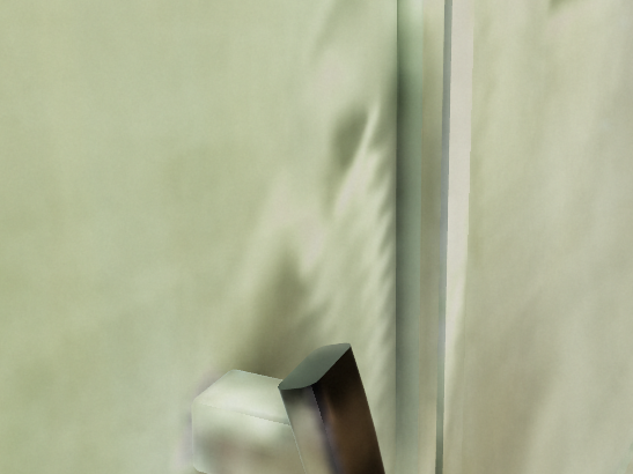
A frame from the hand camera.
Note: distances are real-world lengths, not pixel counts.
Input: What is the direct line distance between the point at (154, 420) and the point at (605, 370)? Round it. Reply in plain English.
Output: Close to 31 cm.
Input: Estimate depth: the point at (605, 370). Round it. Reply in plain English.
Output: 42 cm from the camera.
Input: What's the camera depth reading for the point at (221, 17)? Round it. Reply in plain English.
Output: 14 cm.
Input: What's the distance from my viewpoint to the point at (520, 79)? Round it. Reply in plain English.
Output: Around 26 cm.
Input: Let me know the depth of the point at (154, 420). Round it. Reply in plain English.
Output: Looks like 14 cm.
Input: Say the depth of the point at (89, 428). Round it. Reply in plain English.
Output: The depth is 13 cm.
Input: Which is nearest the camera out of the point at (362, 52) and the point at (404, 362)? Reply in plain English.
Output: The point at (362, 52) sits closer.
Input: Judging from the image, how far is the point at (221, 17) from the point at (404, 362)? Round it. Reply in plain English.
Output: Roughly 10 cm.
